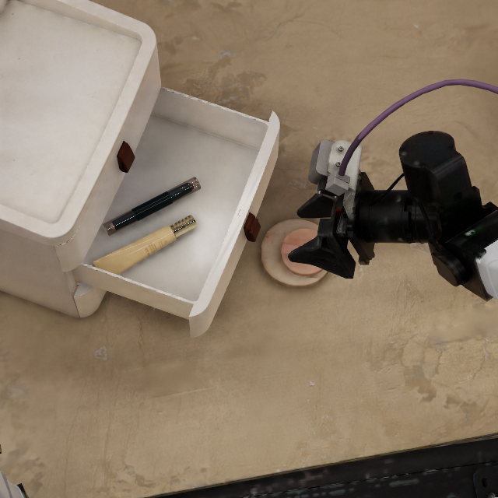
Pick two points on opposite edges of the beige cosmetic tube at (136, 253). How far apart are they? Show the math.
Physical span ~ 2.3 cm
Edge pixels: (131, 243), (140, 261)
Span in the image = sqrt((140 - 131)**2 + (261 - 243)**2) = 20 px
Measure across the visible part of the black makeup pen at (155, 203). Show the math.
Physical span ~ 4.6 cm
Edge pixels: (135, 214), (170, 196)
Span in the image = sqrt((170 - 135)**2 + (214 - 196)**2) = 39 px
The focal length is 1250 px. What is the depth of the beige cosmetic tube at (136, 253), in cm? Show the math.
Depth = focal length * physical span / span in the image = 1250 * 2.3 / 20 = 143.8 cm
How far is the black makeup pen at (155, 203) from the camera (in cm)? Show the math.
Depth = focal length * physical span / span in the image = 1250 * 4.6 / 39 = 147.4 cm
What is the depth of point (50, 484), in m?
1.437
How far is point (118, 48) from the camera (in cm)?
137.8
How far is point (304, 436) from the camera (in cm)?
146.1
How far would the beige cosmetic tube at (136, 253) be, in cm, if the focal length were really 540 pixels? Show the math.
Depth = focal length * physical span / span in the image = 540 * 2.3 / 20 = 62.1 cm
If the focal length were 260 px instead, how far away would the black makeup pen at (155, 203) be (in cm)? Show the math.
Depth = focal length * physical span / span in the image = 260 * 4.6 / 39 = 30.7 cm
